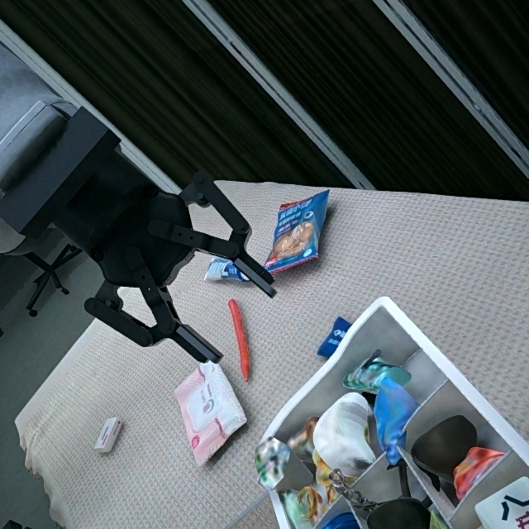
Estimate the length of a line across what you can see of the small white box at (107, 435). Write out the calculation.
Physical size ≈ 6.2 cm
Edges: (100, 452), (116, 417)
Size in pixels = √((116 − 100)² + (452 − 417)²) = 38 px
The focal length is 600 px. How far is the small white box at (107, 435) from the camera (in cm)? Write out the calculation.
Depth = focal length × physical size / size in pixels = 600 × 6.2 / 38 = 97.9 cm
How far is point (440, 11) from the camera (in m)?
1.033
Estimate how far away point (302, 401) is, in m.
0.425
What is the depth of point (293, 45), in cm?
133.0
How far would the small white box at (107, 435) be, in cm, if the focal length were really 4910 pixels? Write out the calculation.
Depth = focal length × physical size / size in pixels = 4910 × 6.2 / 38 = 801.1 cm
